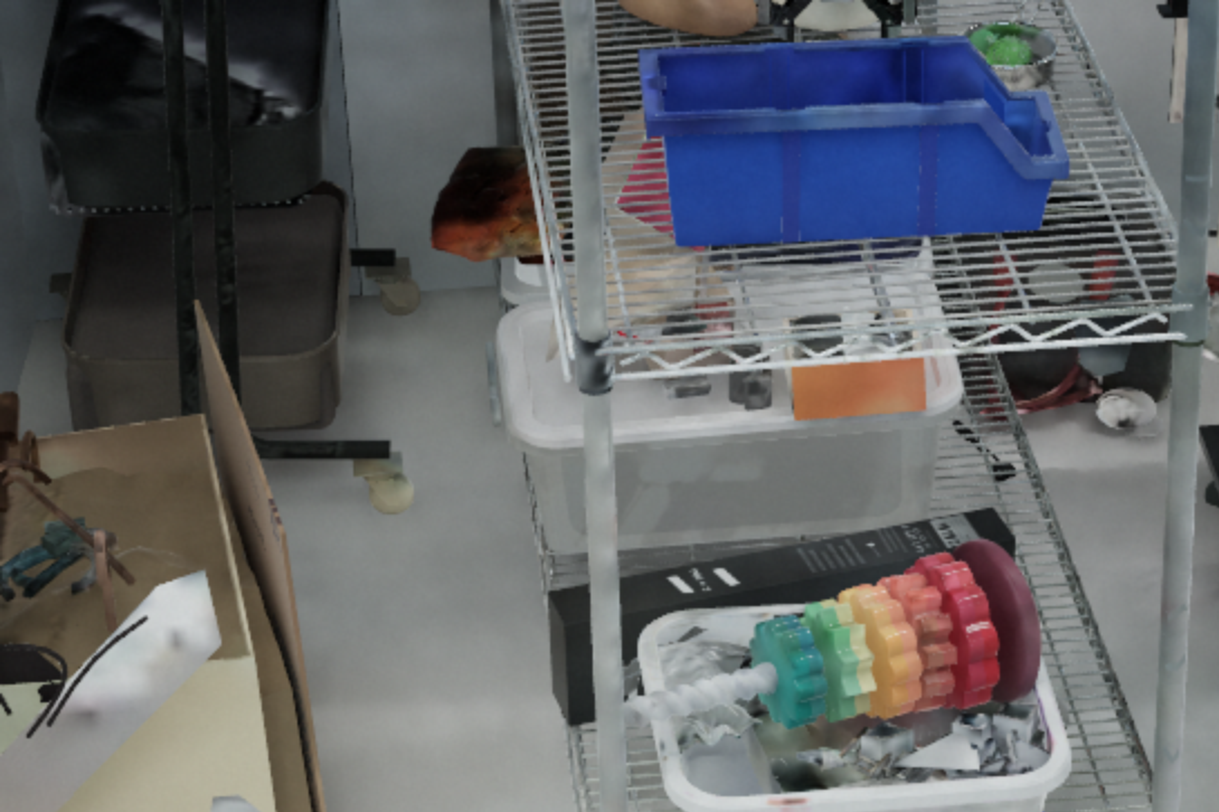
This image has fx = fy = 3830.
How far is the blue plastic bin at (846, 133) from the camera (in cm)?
339.4
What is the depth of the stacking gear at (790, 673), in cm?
345.4
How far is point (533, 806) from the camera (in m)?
3.811
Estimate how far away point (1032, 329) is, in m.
4.447
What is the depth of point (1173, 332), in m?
3.210
